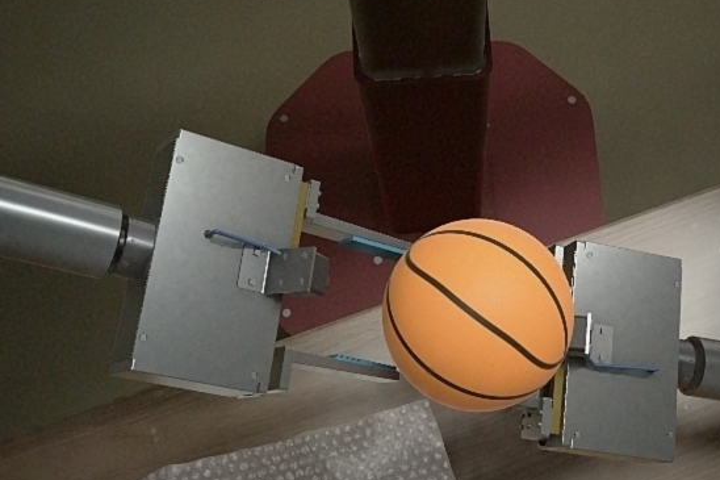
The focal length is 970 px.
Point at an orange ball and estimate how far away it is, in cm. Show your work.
Position in the image: (460, 337)
Edges: (382, 315), (574, 315)
Span in the image = 574 − 382 = 192 px
True span ≈ 11.6 cm
Depth = focal length × true span / span in the image = 970 × 11.6 / 192 = 58.6 cm
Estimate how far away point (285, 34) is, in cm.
193.4
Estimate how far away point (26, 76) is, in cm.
192.7
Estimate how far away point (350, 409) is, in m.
0.863
